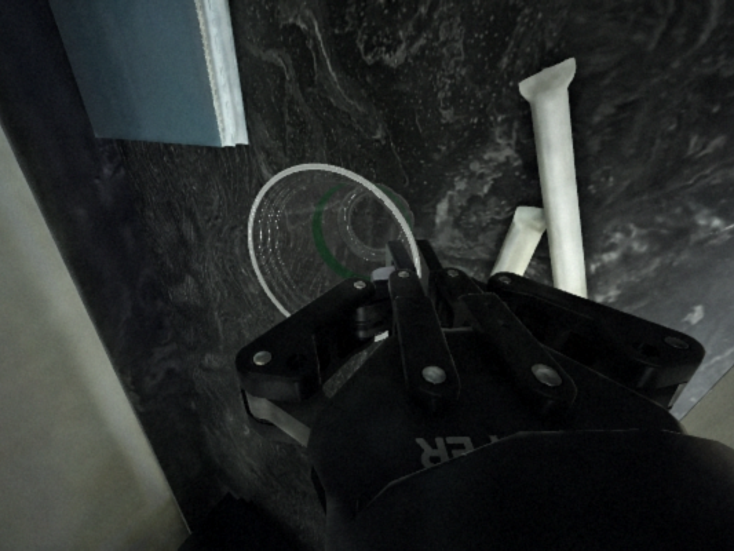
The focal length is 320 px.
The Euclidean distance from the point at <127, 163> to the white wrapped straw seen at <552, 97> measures 48cm.
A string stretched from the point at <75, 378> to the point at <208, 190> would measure 38cm.
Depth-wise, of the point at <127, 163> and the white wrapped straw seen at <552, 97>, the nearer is the white wrapped straw seen at <552, 97>.
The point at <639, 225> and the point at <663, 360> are 12cm apart.
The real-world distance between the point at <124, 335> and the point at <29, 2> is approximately 41cm.
